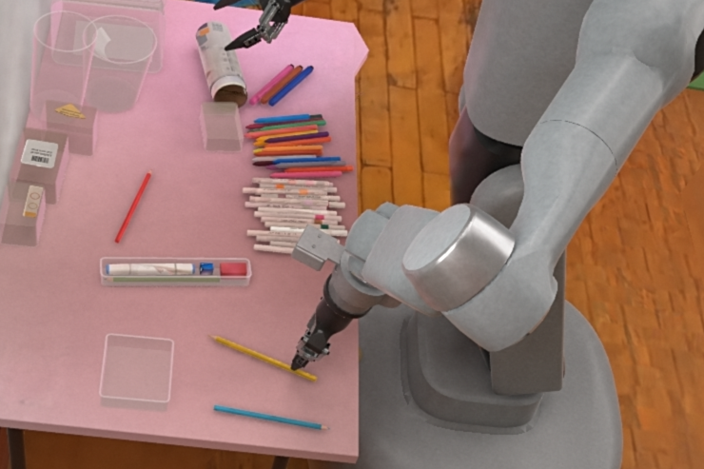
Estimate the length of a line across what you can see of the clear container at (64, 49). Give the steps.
Real span ≈ 13.8 cm
Endpoints: (62, 101), (66, 10)
Span in pixels = √((66 − 62)² + (101 − 10)²) = 91 px
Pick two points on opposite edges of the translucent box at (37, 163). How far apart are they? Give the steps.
Real span ≈ 8.1 cm
Endpoints: (14, 158), (65, 171)
Span in pixels = √((65 − 14)² + (171 − 158)²) = 53 px
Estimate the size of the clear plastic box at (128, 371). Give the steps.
Real span ≈ 9.8 cm
Endpoints: (101, 369), (171, 376)
Span in pixels = √((171 − 101)² + (376 − 369)²) = 70 px
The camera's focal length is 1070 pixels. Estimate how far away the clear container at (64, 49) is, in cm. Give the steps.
Depth = focal length × real span ÷ span in pixels = 1070 × 13.8 ÷ 91 = 162.3 cm
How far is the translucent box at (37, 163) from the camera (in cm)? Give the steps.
Depth = focal length × real span ÷ span in pixels = 1070 × 8.1 ÷ 53 = 163.5 cm
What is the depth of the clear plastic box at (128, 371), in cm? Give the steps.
Depth = focal length × real span ÷ span in pixels = 1070 × 9.8 ÷ 70 = 149.8 cm
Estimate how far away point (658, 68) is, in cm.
98.2
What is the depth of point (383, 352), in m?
1.882
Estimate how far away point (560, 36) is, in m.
1.186
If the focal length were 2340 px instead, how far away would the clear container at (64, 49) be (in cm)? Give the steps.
Depth = focal length × real span ÷ span in pixels = 2340 × 13.8 ÷ 91 = 354.9 cm
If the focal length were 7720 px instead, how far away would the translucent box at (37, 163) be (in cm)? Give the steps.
Depth = focal length × real span ÷ span in pixels = 7720 × 8.1 ÷ 53 = 1179.8 cm
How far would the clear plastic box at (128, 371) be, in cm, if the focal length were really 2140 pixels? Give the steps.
Depth = focal length × real span ÷ span in pixels = 2140 × 9.8 ÷ 70 = 299.6 cm
